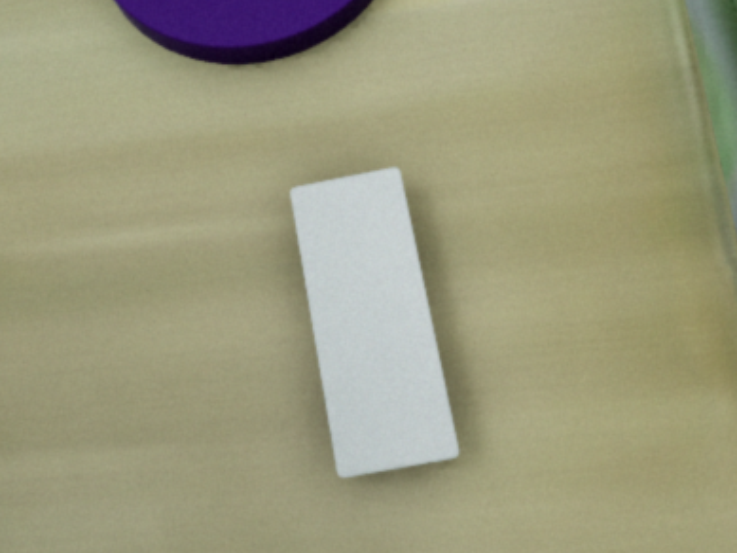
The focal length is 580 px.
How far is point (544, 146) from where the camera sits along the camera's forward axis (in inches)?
4.73

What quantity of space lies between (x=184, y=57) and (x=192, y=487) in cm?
9.1

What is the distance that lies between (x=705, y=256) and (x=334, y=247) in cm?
7.1

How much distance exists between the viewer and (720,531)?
103 mm

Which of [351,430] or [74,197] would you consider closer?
[351,430]

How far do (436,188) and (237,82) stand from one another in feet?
0.161

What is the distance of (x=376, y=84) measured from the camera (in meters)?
0.125

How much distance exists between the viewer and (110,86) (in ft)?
0.418

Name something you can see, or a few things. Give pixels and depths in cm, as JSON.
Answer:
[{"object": "white eraser", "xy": [381, 410], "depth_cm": 10.1}]

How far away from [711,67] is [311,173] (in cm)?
14.1

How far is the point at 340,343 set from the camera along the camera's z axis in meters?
0.103

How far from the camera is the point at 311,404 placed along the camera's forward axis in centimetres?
11.1

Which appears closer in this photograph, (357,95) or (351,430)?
(351,430)

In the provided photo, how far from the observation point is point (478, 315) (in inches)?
4.46

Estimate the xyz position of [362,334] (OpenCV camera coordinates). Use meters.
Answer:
(-0.001, 0.010, 0.104)

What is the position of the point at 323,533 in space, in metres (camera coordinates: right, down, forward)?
(-0.008, 0.047, 0.106)

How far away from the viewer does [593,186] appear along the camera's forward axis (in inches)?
4.64
